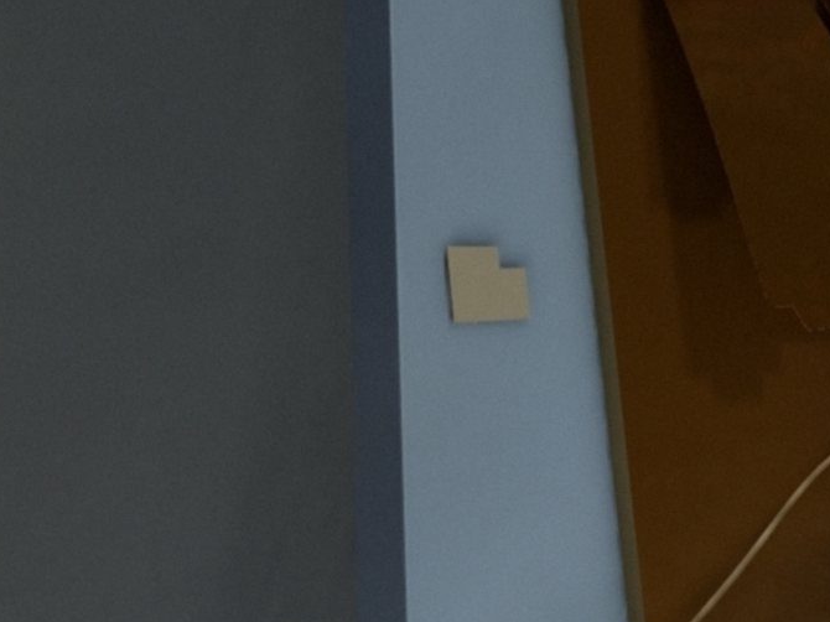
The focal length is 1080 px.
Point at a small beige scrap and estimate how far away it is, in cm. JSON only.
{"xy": [496, 300], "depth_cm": 29.0}
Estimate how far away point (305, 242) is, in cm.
109.4
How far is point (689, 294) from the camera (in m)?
0.333
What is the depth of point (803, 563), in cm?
35.0
